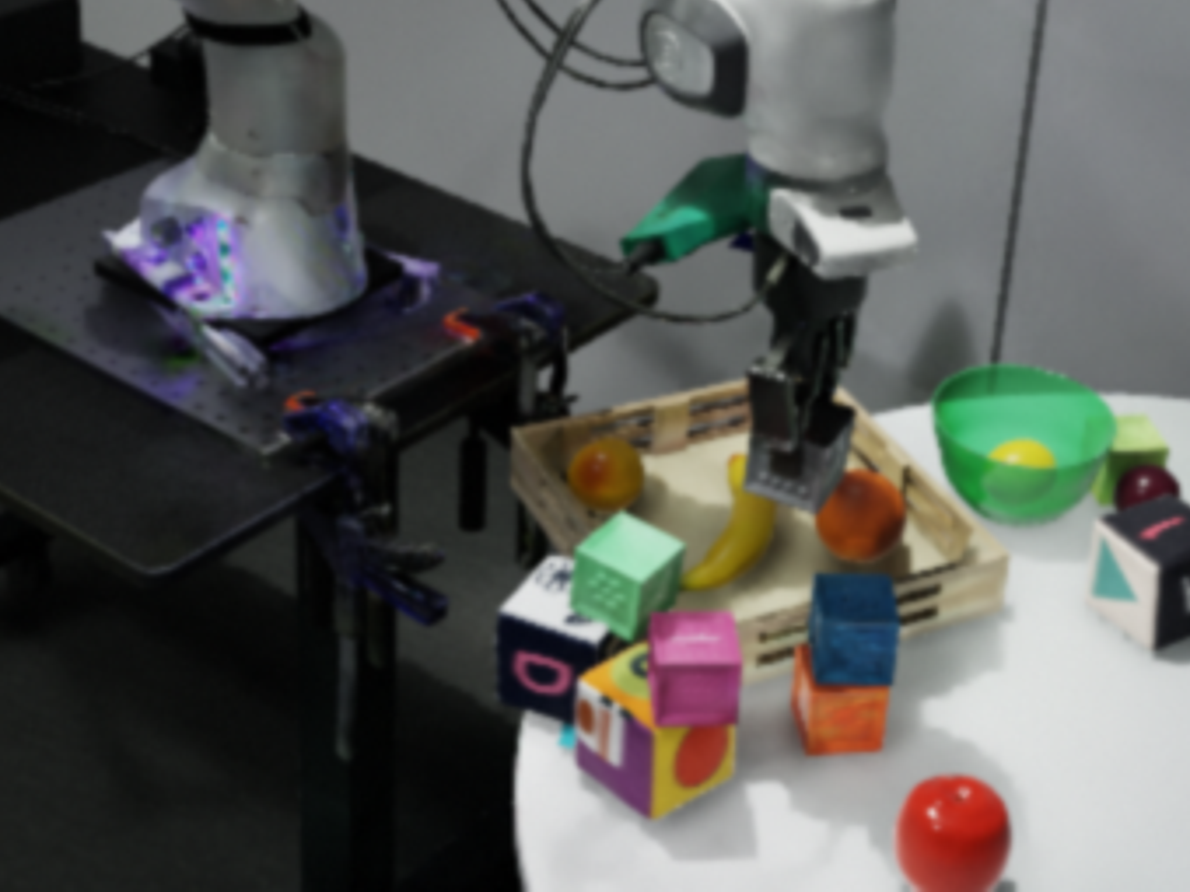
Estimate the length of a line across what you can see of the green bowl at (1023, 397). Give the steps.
Actual size ≈ 15.0 cm
Opposite edges: (931, 399), (1094, 481)
Size in the image = √((1094 − 931)² + (481 − 399)²) = 182 px
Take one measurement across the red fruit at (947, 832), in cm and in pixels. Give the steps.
Actual size ≈ 7.3 cm
Opposite edges: (892, 832), (1010, 832)
Size in the image = 1010 − 892 = 118 px
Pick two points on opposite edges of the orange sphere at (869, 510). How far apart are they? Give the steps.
Actual size ≈ 6.7 cm
Opposite edges: (840, 555), (888, 483)
Size in the image = √((888 − 840)² + (555 − 483)²) = 87 px
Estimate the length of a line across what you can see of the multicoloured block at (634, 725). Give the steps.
Actual size ≈ 11.2 cm
Opposite edges: (581, 675), (702, 791)
Size in the image = √((702 − 581)² + (791 − 675)²) = 168 px
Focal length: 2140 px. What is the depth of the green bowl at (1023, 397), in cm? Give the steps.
Distance = focal length × actual size ÷ size in the image = 2140 × 15.0 ÷ 182 = 176.4 cm
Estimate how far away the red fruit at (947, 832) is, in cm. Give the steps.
Distance = focal length × actual size ÷ size in the image = 2140 × 7.3 ÷ 118 = 132.4 cm
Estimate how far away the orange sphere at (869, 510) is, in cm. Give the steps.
Distance = focal length × actual size ÷ size in the image = 2140 × 6.7 ÷ 87 = 164.8 cm
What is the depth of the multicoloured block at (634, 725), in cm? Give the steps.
Distance = focal length × actual size ÷ size in the image = 2140 × 11.2 ÷ 168 = 142.7 cm
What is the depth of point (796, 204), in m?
1.286
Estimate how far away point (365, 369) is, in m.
1.759
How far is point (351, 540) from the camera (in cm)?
165.0
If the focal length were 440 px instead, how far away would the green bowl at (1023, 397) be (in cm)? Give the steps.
Distance = focal length × actual size ÷ size in the image = 440 × 15.0 ÷ 182 = 36.3 cm
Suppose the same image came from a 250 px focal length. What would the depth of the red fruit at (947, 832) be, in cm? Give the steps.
Distance = focal length × actual size ÷ size in the image = 250 × 7.3 ÷ 118 = 15.5 cm
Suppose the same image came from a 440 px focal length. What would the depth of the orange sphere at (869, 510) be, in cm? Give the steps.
Distance = focal length × actual size ÷ size in the image = 440 × 6.7 ÷ 87 = 33.9 cm
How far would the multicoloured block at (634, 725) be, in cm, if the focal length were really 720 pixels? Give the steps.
Distance = focal length × actual size ÷ size in the image = 720 × 11.2 ÷ 168 = 48.0 cm
